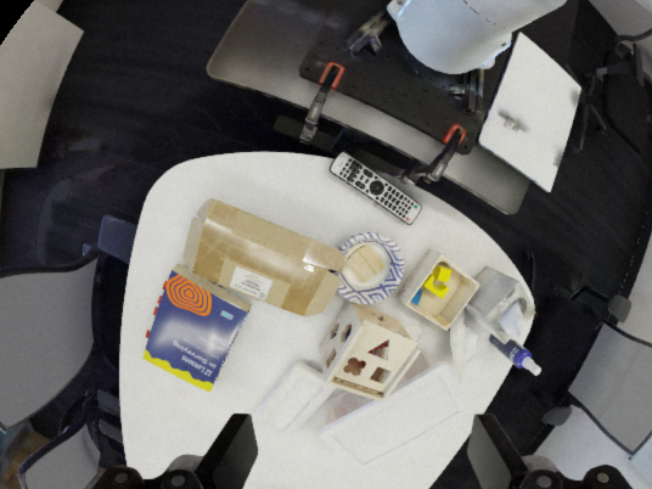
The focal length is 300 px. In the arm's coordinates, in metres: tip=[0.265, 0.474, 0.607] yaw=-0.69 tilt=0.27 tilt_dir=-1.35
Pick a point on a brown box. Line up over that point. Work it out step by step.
Brown box: at (271, 252)
Going straight down, the gripper lands at: (309, 231)
Error right in the image ≈ -0.070 m
Error up in the image ≈ -0.022 m
Image right, in the arm's axes = (cos(yaw), sin(yaw)) = (cos(-0.69), sin(-0.69)) = (0.771, -0.637)
Image up, in the arm's axes = (-sin(yaw), cos(yaw)) = (0.637, 0.771)
Move = error right × image right + error up × image up = -0.070 × (0.771, -0.637) + (-0.022) × (0.637, 0.771) = (-0.068, 0.028) m
New position = tip + move = (0.265, 0.474) + (-0.068, 0.028) = (0.197, 0.502) m
Length of the move = √((-0.068)² + 0.028²) = 0.074 m
Lined up already (within 0.02 m)? 0.074 ≥ 0.02, so no
